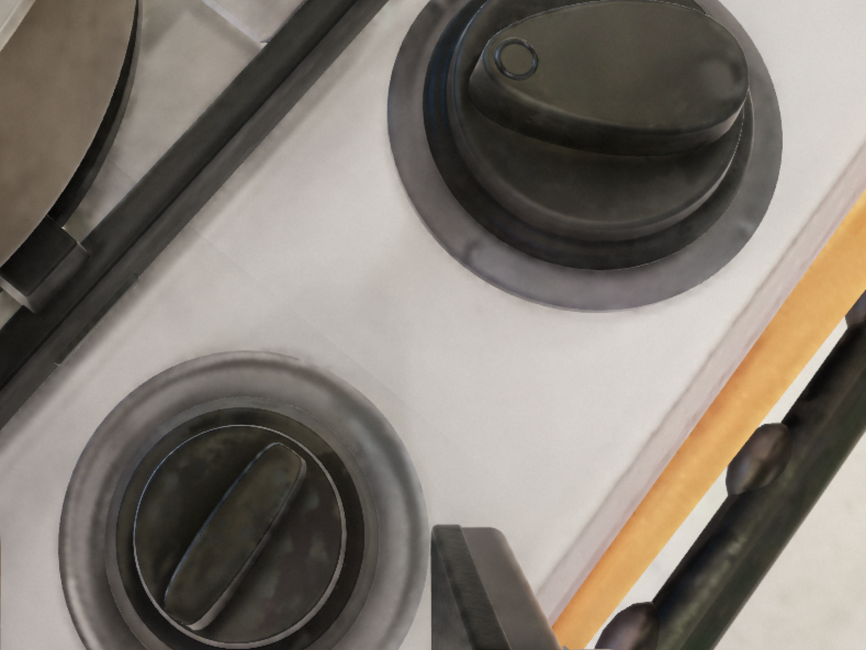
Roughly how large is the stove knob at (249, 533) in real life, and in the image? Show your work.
True span ≈ 3.6 cm
Edge pixels: (141, 642), (342, 441)
Span in the image = √((342 − 141)² + (642 − 441)²) = 284 px
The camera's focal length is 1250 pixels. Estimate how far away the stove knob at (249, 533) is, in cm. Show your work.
Distance = focal length × true span / span in the image = 1250 × 3.6 / 284 = 15.8 cm
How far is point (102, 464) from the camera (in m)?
0.173
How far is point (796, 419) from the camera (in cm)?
25.4
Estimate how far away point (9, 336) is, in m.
0.169
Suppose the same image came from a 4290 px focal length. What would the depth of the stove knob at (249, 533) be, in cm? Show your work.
Distance = focal length × true span / span in the image = 4290 × 3.6 / 284 = 54.4 cm
